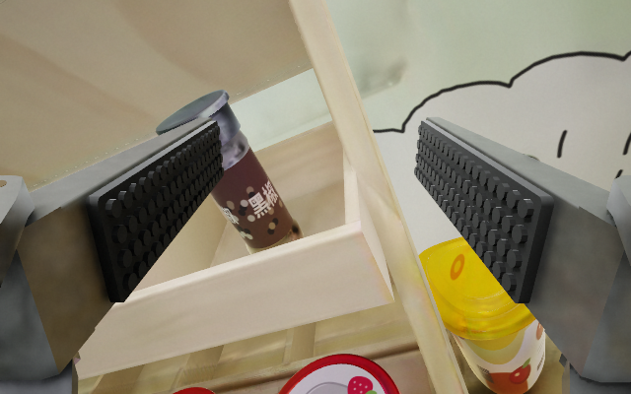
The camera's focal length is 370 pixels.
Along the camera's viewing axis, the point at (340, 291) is 0.18 m out.
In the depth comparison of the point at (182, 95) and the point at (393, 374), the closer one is the point at (182, 95).
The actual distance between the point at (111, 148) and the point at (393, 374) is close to 0.29 m.
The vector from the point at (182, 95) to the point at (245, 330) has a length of 0.16 m.
